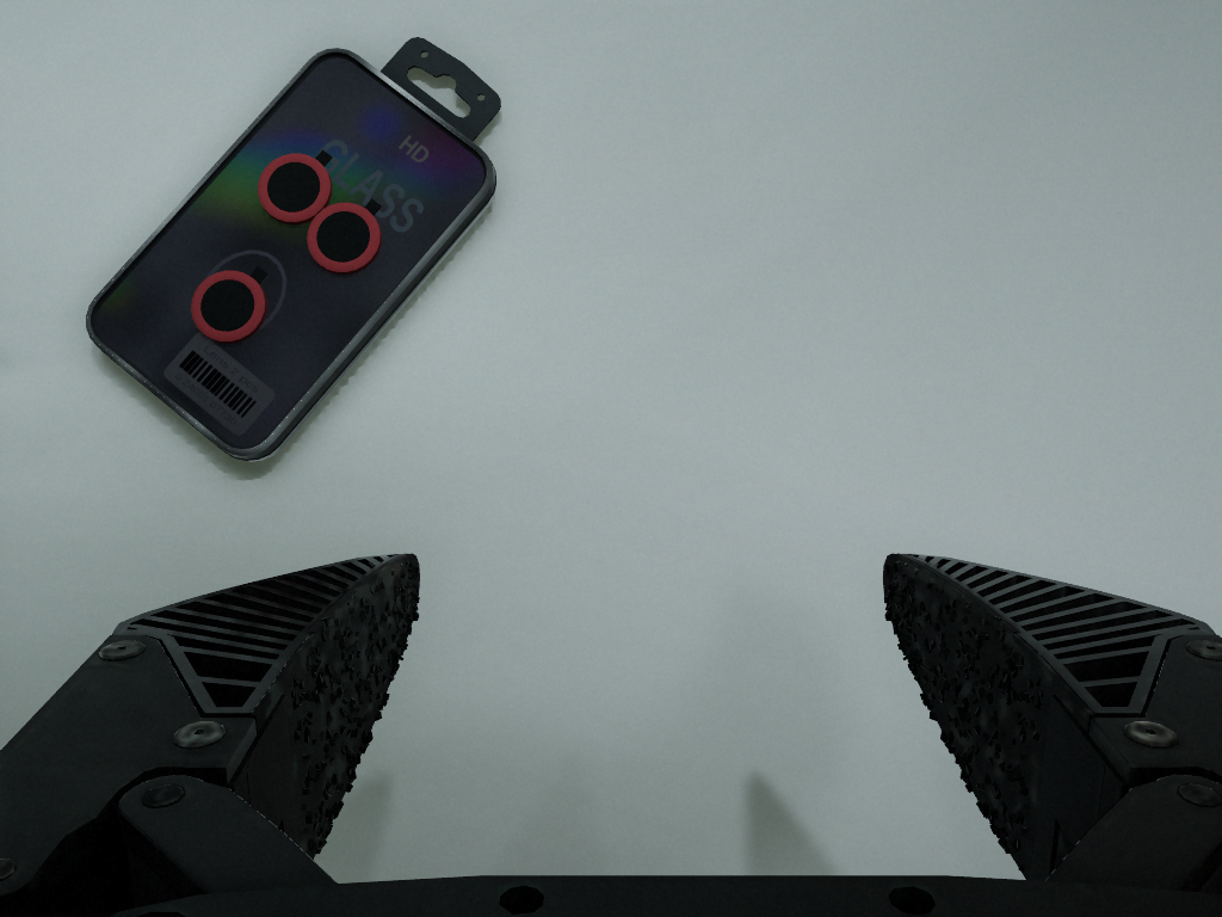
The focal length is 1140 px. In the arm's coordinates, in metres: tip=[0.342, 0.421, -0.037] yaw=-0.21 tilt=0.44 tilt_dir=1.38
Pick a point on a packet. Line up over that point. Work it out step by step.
Packet: at (197, 293)
Where the gripper would land: (641, 578)
Offset right in the image ≈ -0.103 m
Offset up in the image ≈ 0.064 m
Image right, in the arm's axes = (cos(yaw), sin(yaw)) = (cos(-0.21), sin(-0.21)) = (0.978, -0.208)
Image up, in the arm's axes = (-sin(yaw), cos(yaw)) = (0.208, 0.978)
Move = offset right × image right + offset up × image up = -0.103 × (0.978, -0.208) + 0.064 × (0.208, 0.978) = (-0.087, 0.084) m
New position = tip + move = (0.342, 0.421) + (-0.087, 0.084) = (0.255, 0.505) m
Length of the move = √((-0.087)² + 0.084²) = 0.121 m
Lined up already (within 0.02 m)? 0.121 ≥ 0.02, so no
